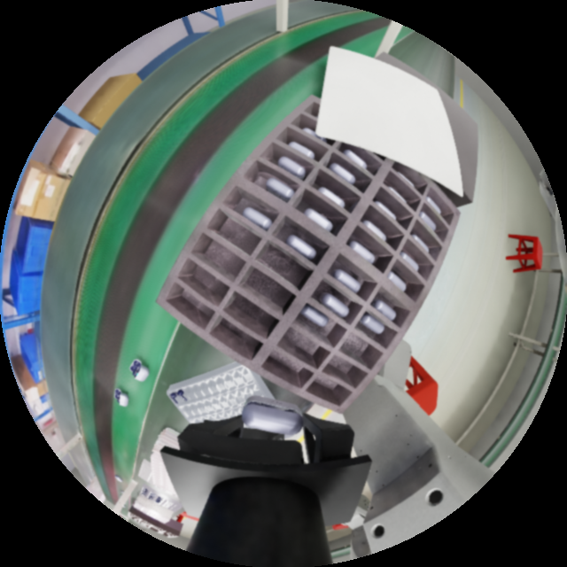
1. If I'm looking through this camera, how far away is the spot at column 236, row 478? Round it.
2 in from the camera.
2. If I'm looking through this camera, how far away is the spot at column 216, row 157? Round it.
15 in from the camera.
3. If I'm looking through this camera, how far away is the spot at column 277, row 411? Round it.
6 in from the camera.
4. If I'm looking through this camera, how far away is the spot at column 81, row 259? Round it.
15 in from the camera.
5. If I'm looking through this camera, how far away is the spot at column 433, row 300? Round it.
47 in from the camera.
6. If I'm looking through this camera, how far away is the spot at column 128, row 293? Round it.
16 in from the camera.
